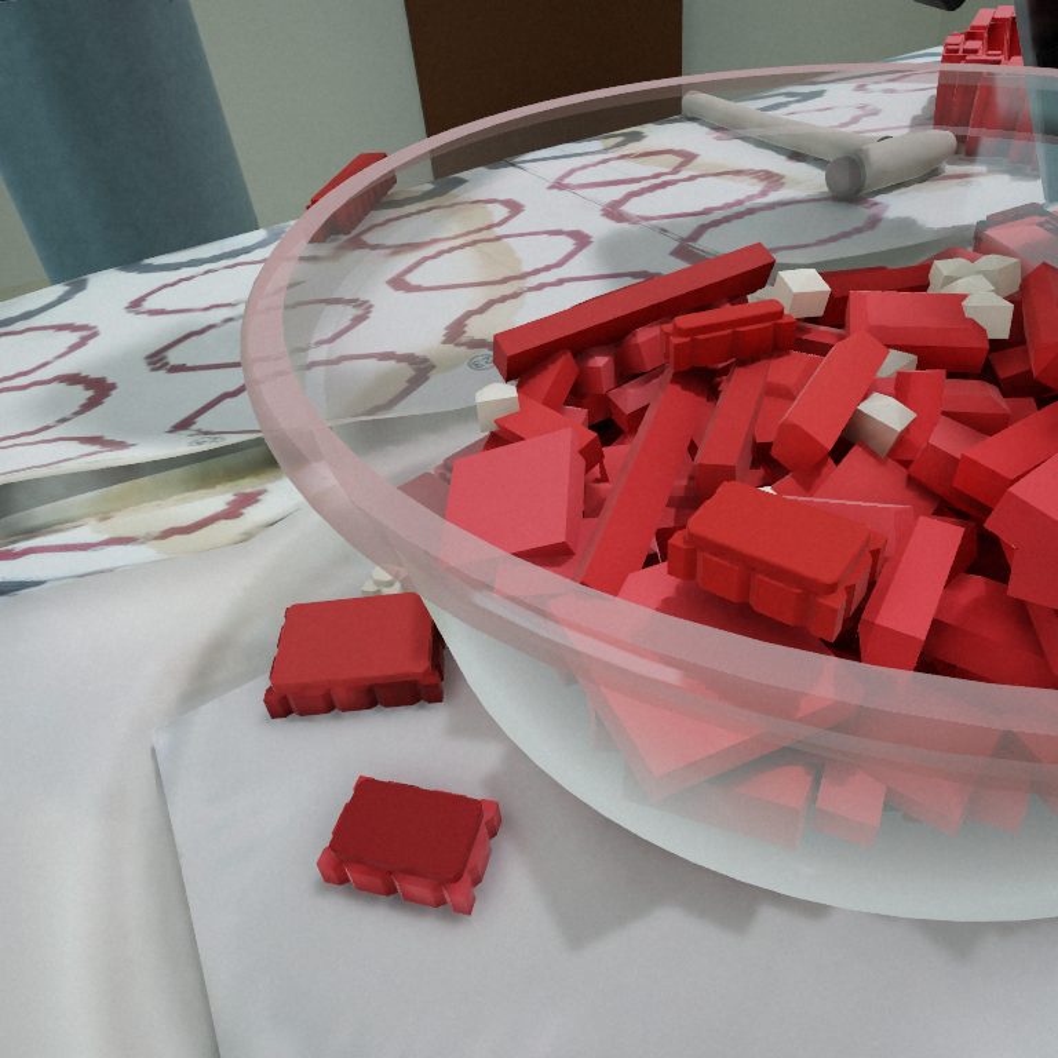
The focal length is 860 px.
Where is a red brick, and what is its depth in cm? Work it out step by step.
Pixel: (357, 663)
Endpoints: (273, 662), (444, 645)
Span in pixels = √((444 - 273)² + (662 - 645)²) = 172 px
True span ≈ 3.2 cm
Distance from the camera = focal length · true span / span in pixels = 860 · 3.2 / 172 = 16.0 cm
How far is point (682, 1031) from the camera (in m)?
0.113
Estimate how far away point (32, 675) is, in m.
0.180
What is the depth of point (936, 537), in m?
0.123
